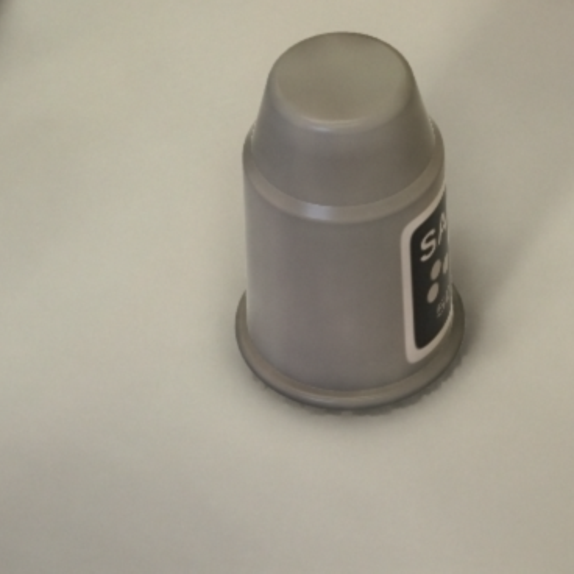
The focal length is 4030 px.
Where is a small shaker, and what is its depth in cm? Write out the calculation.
Position in the image: (314, 326)
Opposite edges: (350, 33), (350, 411)
Apparent size = 411 - 33 = 378 px
True size ≈ 7.8 cm
Distance from the camera = focal length · true size / apparent size = 4030 · 7.8 / 378 = 83.2 cm
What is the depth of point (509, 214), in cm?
84.0
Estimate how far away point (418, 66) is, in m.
0.874
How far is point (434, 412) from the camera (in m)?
0.802
